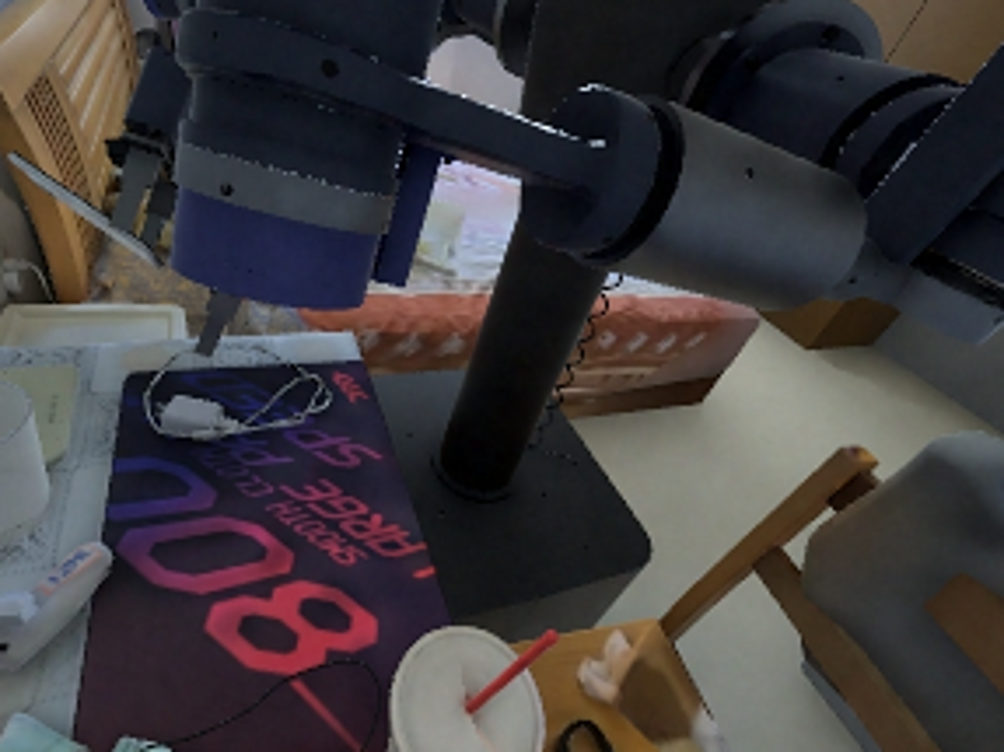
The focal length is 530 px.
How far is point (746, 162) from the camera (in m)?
0.22
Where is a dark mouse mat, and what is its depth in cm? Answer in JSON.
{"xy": [313, 540], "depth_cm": 52.9}
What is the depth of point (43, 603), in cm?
40.6
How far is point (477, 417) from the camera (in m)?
0.94
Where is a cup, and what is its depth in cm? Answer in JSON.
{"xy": [491, 736], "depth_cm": 32.7}
